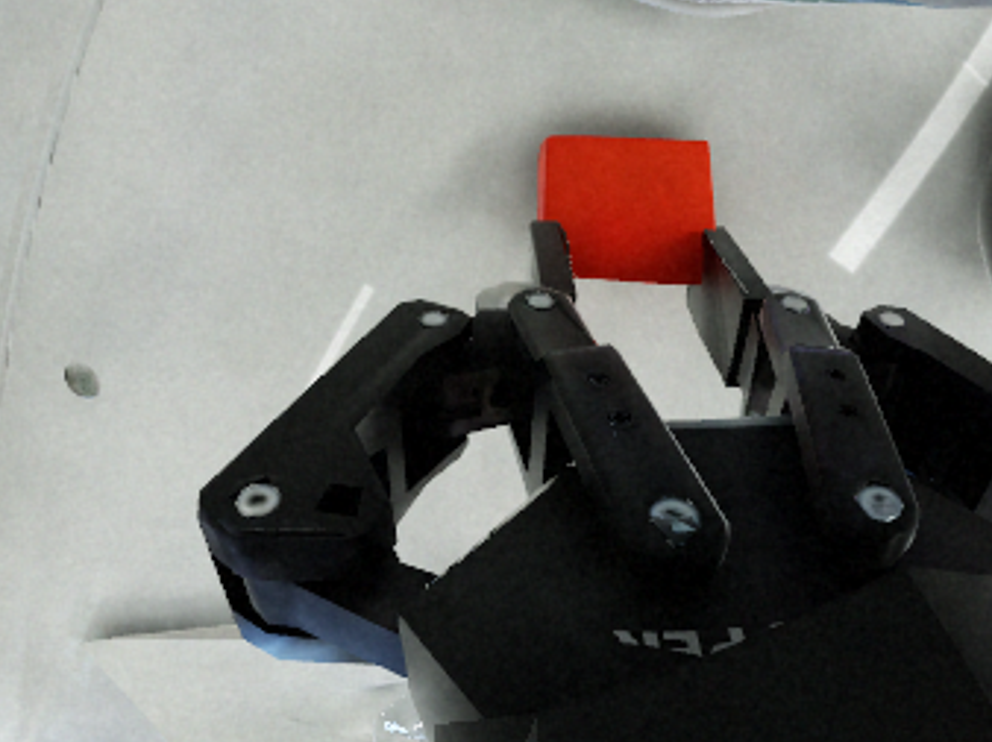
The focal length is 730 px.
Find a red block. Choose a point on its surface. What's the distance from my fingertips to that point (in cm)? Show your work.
Where the fingertips would meet: at (624, 262), depth: about 17.3 cm
Red block: at (591, 180), depth: about 16.8 cm
Ahead = object depth - fingertip depth = 16.8 - 17.3 = -0.5 cm
Right of the fingertips: about -0.8 cm
Down from the fingertips: about -1.9 cm
Distance = sqrt(ahead^2 + right^2 + down^2) = sqrt((-0.5)^2 + (-0.8)^2 + (-1.9)^2) = 2.1 cm
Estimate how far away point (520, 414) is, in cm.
12.8
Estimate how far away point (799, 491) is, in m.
0.087
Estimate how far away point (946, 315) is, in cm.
21.5
